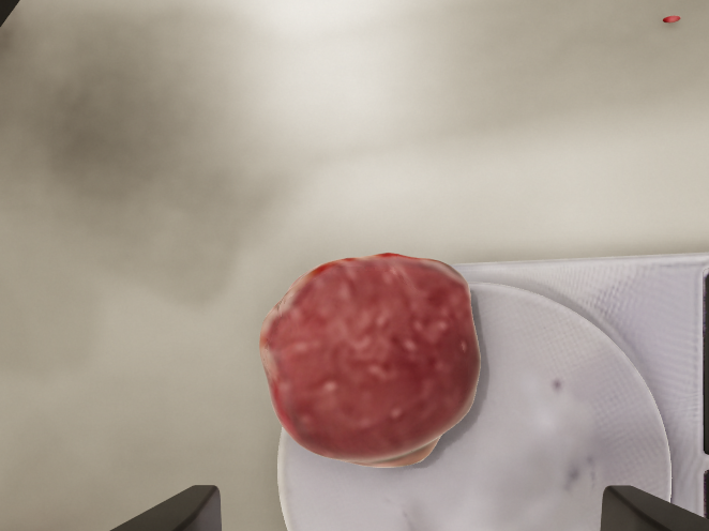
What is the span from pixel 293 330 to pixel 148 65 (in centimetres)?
14.8

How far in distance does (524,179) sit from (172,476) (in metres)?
0.196

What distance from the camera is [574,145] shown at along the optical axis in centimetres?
26.9

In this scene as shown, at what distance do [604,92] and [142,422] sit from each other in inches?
9.30

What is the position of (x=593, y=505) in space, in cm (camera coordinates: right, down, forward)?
(8.4, 8.5, 23.5)

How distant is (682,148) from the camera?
26.4 centimetres

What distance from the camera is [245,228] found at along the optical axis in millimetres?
287

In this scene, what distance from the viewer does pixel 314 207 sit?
28.3cm

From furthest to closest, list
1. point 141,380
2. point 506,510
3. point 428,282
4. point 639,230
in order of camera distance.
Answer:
point 141,380 → point 639,230 → point 506,510 → point 428,282

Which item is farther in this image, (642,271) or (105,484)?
(105,484)

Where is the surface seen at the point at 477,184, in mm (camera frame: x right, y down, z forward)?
(50, -33, 275)

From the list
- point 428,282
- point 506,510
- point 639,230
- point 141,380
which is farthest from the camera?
point 141,380

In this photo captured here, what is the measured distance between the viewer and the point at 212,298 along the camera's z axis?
29.0cm

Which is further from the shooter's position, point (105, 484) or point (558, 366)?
point (105, 484)

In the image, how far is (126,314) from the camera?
0.295 metres

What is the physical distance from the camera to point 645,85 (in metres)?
0.265

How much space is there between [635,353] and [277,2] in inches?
7.77

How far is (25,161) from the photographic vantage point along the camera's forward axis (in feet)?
0.978

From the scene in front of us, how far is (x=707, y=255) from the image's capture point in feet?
0.798

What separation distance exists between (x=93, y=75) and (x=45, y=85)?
0.072 ft

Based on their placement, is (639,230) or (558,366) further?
(639,230)

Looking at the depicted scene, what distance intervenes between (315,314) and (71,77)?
6.70 inches

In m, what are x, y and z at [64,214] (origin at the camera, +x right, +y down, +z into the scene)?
(-0.125, -0.022, 0.297)
